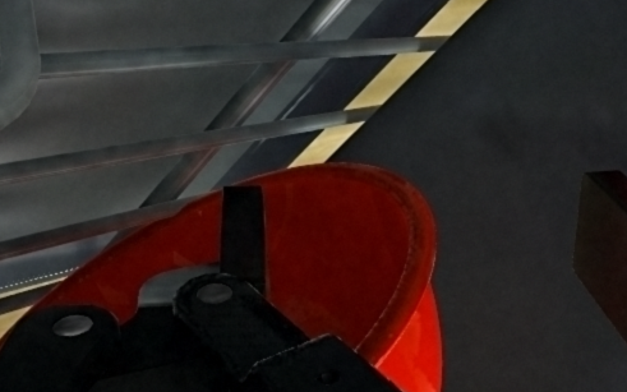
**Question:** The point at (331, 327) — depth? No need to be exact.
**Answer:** 22 centimetres

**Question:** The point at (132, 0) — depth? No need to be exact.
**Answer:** 17 centimetres

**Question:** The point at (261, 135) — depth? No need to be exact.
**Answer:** 22 centimetres

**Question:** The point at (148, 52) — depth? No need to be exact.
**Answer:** 15 centimetres

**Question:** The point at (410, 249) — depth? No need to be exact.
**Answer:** 16 centimetres

